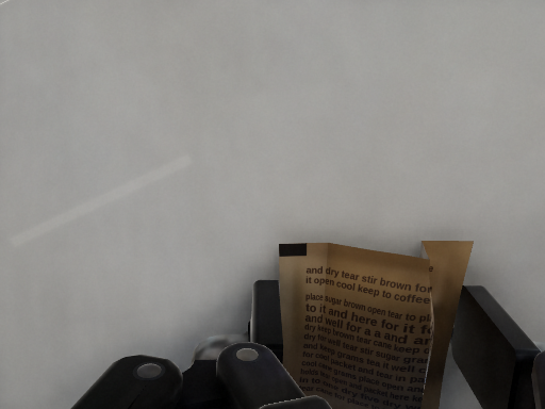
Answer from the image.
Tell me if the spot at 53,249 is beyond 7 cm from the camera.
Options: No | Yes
Yes

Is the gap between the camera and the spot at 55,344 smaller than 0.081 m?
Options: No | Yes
No

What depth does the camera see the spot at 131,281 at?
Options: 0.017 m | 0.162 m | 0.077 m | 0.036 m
0.162 m

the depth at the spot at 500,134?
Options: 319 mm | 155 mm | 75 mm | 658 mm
155 mm

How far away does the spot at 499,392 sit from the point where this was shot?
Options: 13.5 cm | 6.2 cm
13.5 cm

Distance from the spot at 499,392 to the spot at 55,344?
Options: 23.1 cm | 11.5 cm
11.5 cm

